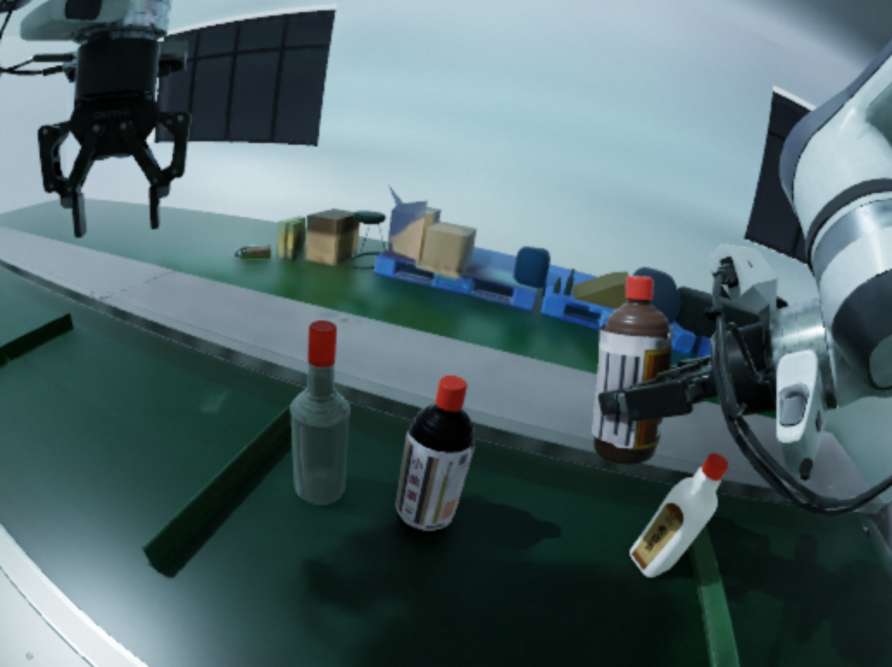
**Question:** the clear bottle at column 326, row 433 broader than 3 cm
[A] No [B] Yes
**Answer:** B

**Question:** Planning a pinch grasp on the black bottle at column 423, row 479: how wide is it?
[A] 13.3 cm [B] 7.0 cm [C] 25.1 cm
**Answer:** B

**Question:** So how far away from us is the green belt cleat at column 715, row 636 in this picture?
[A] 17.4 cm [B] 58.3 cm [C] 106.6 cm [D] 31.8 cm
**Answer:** D

